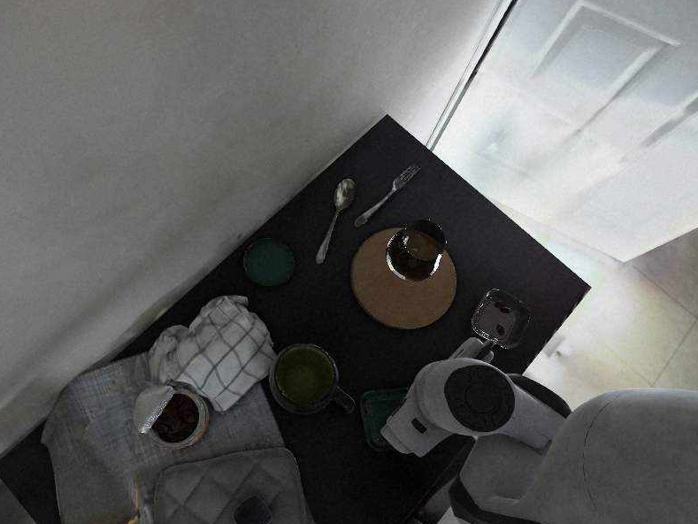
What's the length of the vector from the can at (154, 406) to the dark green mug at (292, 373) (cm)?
21.7 cm
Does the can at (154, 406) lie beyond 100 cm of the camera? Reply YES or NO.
NO
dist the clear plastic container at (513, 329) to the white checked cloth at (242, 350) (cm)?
46.2 cm
